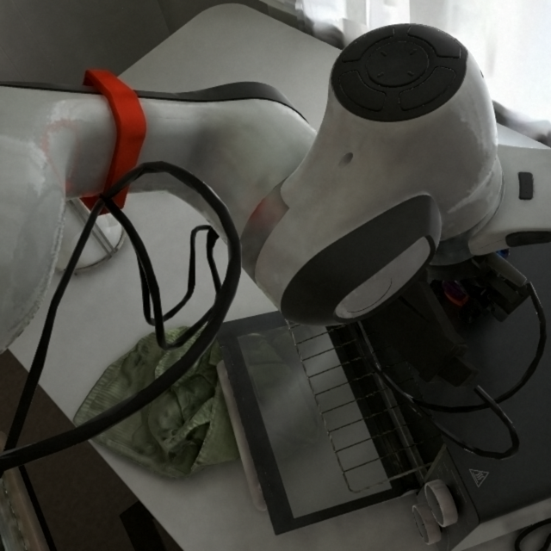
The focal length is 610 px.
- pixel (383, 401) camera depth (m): 0.765
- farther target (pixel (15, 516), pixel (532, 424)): pixel (15, 516)
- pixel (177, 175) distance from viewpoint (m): 0.280
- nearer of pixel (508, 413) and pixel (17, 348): pixel (508, 413)
